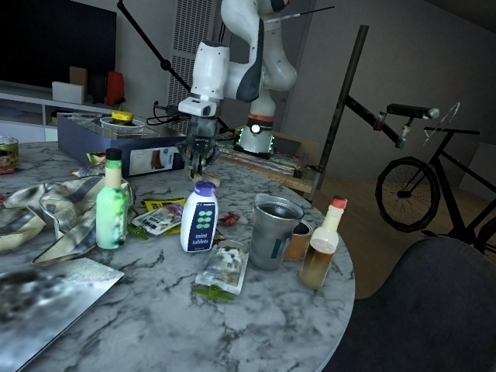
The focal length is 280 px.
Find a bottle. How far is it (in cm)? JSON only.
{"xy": [315, 261], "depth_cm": 48.8}
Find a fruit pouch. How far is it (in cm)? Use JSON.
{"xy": [149, 222], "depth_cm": 58.1}
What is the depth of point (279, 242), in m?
0.500
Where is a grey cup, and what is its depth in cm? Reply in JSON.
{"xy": [277, 239], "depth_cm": 49.8}
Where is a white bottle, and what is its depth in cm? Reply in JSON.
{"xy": [198, 229], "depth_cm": 52.0}
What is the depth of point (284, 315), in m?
0.438
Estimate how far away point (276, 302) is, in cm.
46.1
